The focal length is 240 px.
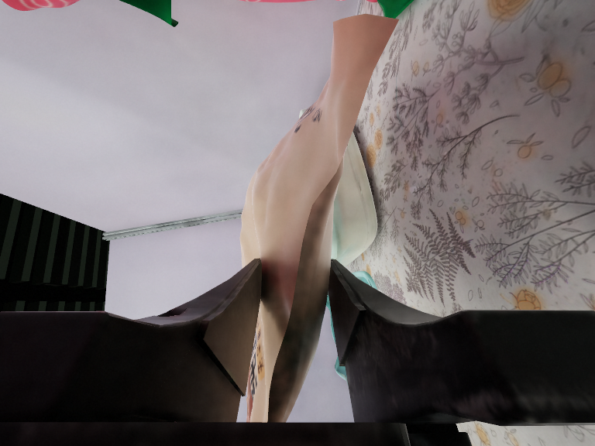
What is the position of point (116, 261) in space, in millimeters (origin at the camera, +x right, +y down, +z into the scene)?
(-775, 164, 1017)

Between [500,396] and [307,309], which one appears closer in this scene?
[500,396]

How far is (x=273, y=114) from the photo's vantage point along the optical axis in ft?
1.884

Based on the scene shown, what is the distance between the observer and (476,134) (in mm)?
190

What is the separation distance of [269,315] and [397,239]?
28.3cm

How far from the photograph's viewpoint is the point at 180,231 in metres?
1.056

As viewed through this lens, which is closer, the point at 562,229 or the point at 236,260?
the point at 562,229

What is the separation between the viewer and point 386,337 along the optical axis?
6.1 cm

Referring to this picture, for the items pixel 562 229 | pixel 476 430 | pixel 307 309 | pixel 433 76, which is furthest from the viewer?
pixel 476 430

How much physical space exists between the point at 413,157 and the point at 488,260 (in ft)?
0.454

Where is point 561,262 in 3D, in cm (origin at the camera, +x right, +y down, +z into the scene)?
(16.1, 2.4, 14.5)

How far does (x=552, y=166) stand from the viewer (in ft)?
0.462

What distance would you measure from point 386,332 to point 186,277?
3.509ft

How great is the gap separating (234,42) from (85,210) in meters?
0.817

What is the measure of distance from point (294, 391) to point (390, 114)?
1.084 feet

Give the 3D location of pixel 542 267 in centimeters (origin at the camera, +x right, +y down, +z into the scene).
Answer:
(16.1, 2.9, 15.6)

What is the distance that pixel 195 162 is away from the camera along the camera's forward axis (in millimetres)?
691

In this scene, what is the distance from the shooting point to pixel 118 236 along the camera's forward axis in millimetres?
1024

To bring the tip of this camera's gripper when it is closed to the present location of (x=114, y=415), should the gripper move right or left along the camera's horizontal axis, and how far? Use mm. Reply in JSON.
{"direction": "left", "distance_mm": 25}

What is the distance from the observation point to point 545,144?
14.3cm

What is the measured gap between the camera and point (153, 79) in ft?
1.448

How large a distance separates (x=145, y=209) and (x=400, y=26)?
3.149 feet

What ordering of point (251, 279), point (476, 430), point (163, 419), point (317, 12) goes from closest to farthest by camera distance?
point (163, 419)
point (251, 279)
point (476, 430)
point (317, 12)

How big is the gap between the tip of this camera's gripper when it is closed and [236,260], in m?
0.919

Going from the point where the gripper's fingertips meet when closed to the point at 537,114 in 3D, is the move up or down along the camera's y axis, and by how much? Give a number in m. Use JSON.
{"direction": "up", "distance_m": 0.086}

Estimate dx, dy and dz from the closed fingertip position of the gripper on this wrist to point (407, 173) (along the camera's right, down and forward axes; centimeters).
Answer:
(14.1, -8.2, 15.8)

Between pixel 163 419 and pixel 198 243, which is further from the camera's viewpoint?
pixel 198 243
